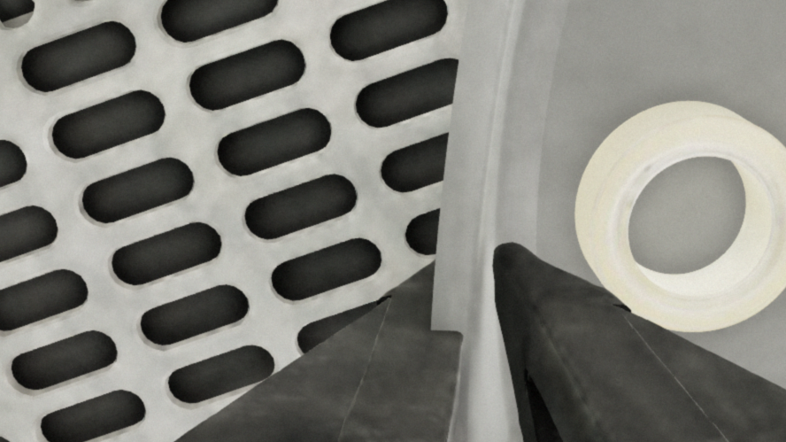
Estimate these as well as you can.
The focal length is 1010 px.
Question: how far are the fingertips from the grey shopping basket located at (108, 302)?
Answer: Around 87 millimeters, I'd say.

